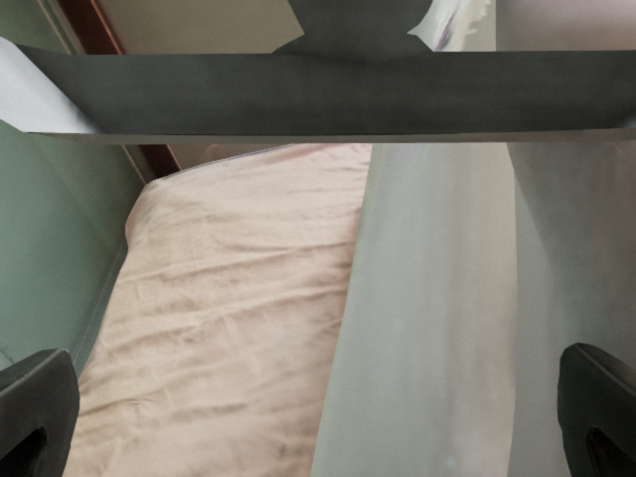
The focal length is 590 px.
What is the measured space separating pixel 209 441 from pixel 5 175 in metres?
0.832

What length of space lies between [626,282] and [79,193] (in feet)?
4.361

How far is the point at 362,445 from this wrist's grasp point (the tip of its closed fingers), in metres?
0.090

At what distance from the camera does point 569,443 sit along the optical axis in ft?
0.347

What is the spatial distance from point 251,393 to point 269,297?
4.07 inches

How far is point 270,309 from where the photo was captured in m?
0.552

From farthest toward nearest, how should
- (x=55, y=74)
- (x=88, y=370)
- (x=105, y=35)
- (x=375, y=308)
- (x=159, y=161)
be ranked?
(x=159, y=161), (x=105, y=35), (x=88, y=370), (x=375, y=308), (x=55, y=74)

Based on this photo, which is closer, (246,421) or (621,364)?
(621,364)

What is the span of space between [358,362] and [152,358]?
1.205 ft

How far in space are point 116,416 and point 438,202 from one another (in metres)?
0.381

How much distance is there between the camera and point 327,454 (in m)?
0.238

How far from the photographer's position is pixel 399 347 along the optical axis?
0.621ft

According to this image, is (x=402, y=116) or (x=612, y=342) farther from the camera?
(x=612, y=342)

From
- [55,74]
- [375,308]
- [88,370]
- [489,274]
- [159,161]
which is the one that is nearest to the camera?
[55,74]

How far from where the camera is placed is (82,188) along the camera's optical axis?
1314 millimetres

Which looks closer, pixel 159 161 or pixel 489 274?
pixel 489 274

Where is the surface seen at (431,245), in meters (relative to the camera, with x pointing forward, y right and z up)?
(0.208, 0.040, -0.003)

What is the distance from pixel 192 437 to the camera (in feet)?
1.528

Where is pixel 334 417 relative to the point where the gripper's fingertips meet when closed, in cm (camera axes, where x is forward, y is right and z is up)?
(12.9, 0.7, -4.8)

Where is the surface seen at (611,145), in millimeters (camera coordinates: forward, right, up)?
(88, 44, 14)

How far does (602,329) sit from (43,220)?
1.192 m

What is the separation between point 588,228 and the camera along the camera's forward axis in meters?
0.102

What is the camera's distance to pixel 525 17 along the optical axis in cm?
10.3

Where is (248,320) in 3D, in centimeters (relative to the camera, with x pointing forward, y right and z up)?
(55.0, -6.4, -7.7)

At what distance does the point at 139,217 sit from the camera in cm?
76.9

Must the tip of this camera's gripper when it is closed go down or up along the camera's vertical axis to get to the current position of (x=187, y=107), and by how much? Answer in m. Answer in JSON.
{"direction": "up", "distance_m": 0.030}

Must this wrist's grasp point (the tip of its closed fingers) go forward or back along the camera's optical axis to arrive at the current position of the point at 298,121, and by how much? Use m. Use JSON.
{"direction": "back", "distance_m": 0.089}
